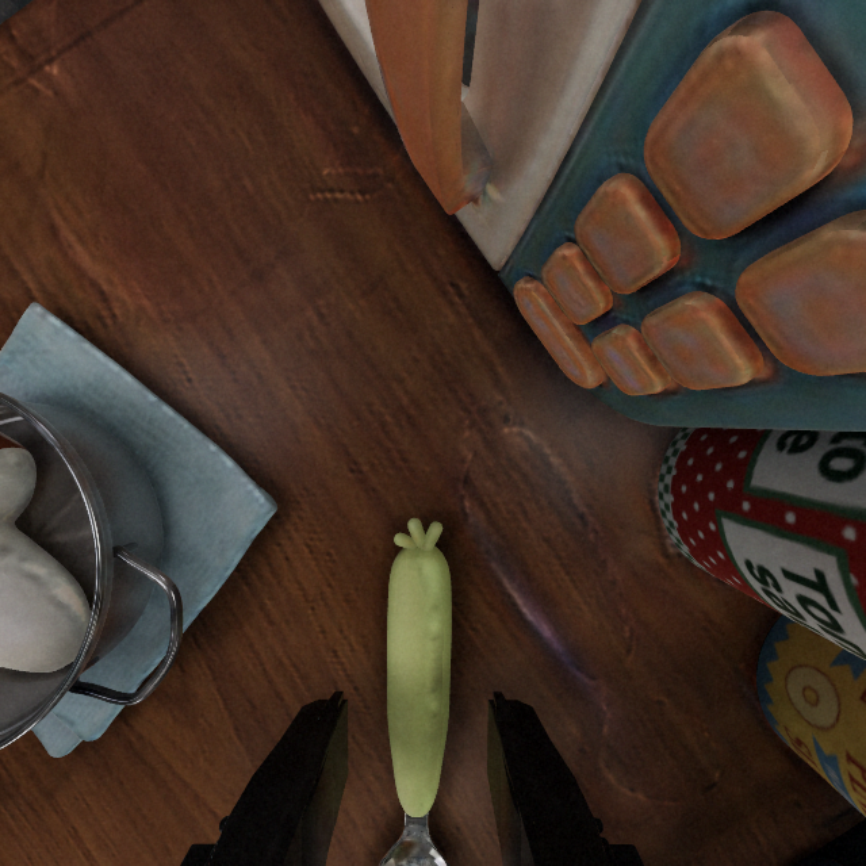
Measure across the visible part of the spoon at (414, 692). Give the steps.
Actual size ≈ 2.0 cm
Edges: (387, 692), (448, 692)
Apparent size = 448 - 387 = 61 px
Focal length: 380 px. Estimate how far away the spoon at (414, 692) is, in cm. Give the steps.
Distance = focal length · actual size / apparent size = 380 · 2.0 / 61 = 12.5 cm
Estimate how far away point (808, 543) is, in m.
0.080
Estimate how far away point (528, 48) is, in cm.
6.2
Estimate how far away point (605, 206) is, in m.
0.061
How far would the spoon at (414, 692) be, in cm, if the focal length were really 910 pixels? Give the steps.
Distance = focal length · actual size / apparent size = 910 · 2.0 / 61 = 29.8 cm
